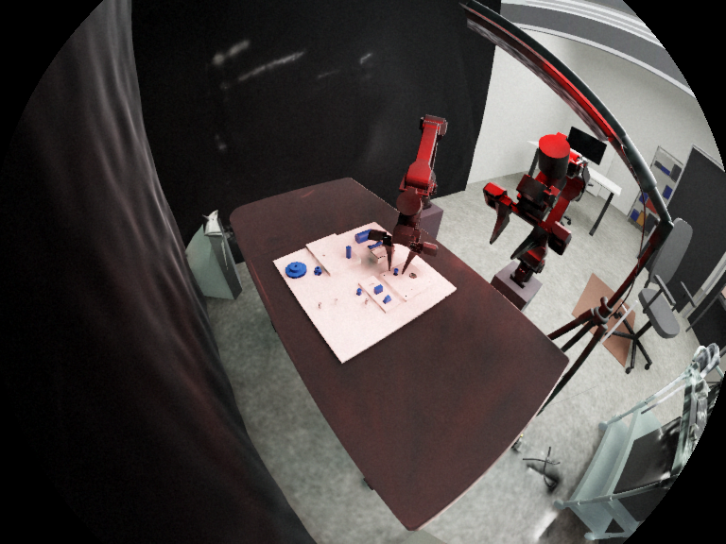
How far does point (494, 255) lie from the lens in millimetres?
2047

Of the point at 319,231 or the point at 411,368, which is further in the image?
the point at 319,231

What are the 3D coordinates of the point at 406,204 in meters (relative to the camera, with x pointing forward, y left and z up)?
(0.572, -0.098, 0.154)

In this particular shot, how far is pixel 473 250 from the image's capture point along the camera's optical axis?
81.54 inches

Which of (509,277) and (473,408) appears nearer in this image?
(473,408)

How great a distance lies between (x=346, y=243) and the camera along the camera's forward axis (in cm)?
81.9

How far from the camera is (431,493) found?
1.110 feet

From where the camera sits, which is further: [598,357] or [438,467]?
[598,357]

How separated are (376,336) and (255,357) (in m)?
1.008

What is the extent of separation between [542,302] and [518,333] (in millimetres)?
1455

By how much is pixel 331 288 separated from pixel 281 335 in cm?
18.4

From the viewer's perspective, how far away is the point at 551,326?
1.515 m

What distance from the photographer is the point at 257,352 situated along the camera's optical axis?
1323 mm

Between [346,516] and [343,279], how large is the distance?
102.8 cm

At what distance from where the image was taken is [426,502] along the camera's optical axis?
32.5 cm

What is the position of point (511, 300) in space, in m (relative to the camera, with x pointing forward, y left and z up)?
(0.732, -0.476, -0.092)

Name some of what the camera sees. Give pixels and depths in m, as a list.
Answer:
- bin (211,230): 1.221 m
- cart (612,425): 0.814 m
- stand (524,47): 0.259 m

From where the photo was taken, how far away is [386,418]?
45.0 cm
